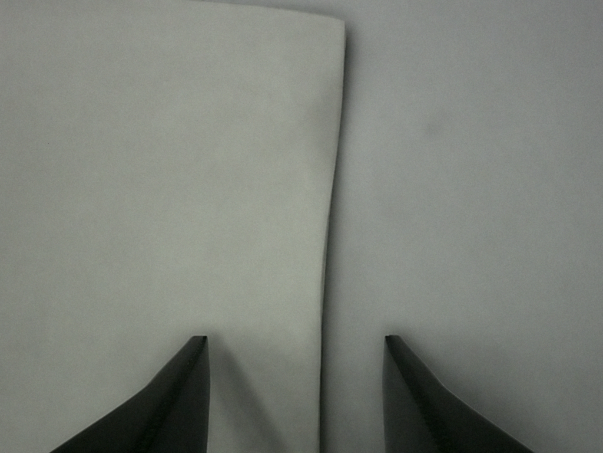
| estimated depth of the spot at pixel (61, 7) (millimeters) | 125 |
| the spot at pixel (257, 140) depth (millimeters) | 128 |
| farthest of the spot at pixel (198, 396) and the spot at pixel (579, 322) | spot at pixel (579, 322) |
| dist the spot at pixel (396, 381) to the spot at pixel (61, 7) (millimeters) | 102 |
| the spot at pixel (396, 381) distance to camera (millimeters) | 112 |
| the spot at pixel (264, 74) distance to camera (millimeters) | 123 |
